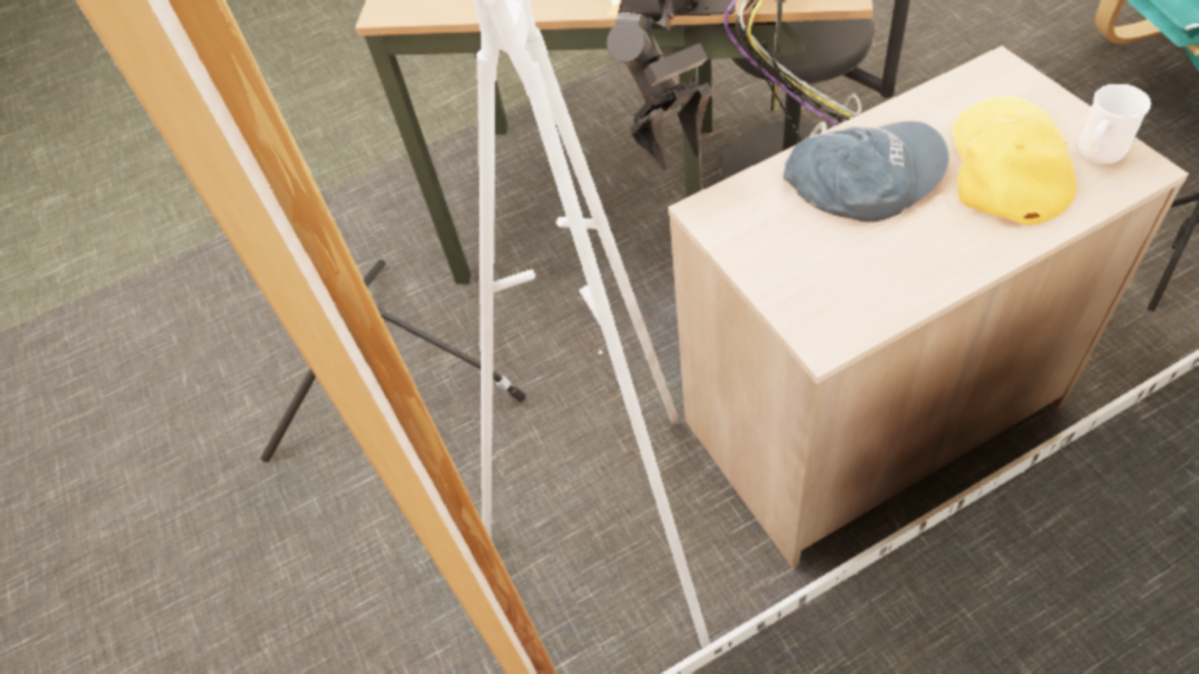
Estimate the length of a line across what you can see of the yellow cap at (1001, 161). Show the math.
True span ≈ 16.8 cm
Opposite edges: (961, 165), (1070, 156)
Span in the image = √((1070 − 961)² + (165 − 156)²) = 109 px
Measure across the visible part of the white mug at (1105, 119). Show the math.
True span ≈ 7.4 cm
Opposite edges: (1090, 112), (1134, 134)
Span in the image = √((1134 − 1090)² + (134 − 112)²) = 49 px
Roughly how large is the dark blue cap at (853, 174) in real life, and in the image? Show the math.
True span ≈ 25.0 cm
Opposite edges: (788, 182), (948, 164)
Span in the image = √((948 − 788)² + (182 − 164)²) = 161 px
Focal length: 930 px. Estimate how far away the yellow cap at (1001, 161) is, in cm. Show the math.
Depth = focal length × true span / span in the image = 930 × 16.8 / 109 = 143.3 cm
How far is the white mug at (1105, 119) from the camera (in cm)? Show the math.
Depth = focal length × true span / span in the image = 930 × 7.4 / 49 = 140.4 cm
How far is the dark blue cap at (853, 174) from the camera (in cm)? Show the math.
Depth = focal length × true span / span in the image = 930 × 25.0 / 161 = 144.4 cm
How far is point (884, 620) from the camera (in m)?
1.75
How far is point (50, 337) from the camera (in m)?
2.42
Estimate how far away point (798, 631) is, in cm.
175.1
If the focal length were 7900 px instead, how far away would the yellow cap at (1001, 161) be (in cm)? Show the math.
Depth = focal length × true span / span in the image = 7900 × 16.8 / 109 = 1217.6 cm
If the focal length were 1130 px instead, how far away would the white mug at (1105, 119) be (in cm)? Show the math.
Depth = focal length × true span / span in the image = 1130 × 7.4 / 49 = 170.7 cm
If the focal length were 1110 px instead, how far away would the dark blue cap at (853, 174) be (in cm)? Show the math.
Depth = focal length × true span / span in the image = 1110 × 25.0 / 161 = 172.4 cm
